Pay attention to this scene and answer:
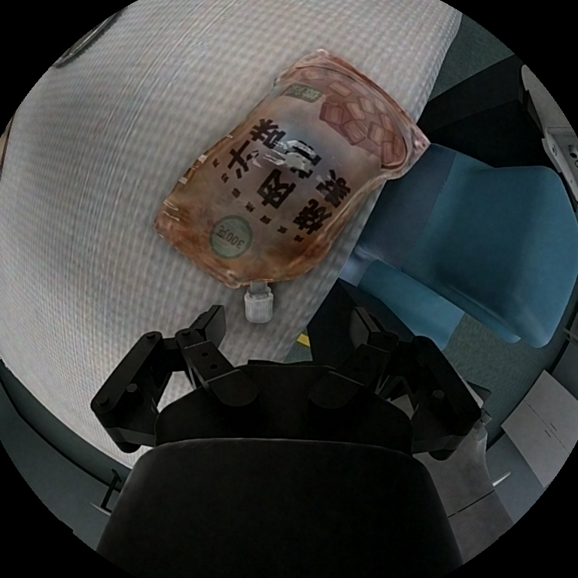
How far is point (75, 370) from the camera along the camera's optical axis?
0.633 ft

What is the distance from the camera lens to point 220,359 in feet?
0.253

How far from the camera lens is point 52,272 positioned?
0.485ft

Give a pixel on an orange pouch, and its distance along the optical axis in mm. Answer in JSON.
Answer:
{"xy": [312, 167], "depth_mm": 98}

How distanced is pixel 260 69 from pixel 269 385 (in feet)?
0.633

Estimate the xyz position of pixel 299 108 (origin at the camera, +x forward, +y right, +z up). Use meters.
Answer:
(0.090, 0.006, 0.093)

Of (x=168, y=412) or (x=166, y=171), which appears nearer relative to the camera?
(x=168, y=412)

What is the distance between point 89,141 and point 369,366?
0.858 feet

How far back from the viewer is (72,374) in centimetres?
19.6

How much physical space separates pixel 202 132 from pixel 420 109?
16.7 cm

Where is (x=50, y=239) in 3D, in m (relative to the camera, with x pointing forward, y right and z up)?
(0.136, -0.251, 0.052)

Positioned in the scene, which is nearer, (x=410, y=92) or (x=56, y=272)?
(x=410, y=92)

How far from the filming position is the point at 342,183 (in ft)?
0.348

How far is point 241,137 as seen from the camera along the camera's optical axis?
0.334 ft

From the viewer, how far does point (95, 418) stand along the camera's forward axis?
22.9 cm

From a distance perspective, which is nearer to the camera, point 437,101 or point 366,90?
point 366,90

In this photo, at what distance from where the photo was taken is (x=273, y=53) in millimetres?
99

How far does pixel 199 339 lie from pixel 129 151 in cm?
15.5
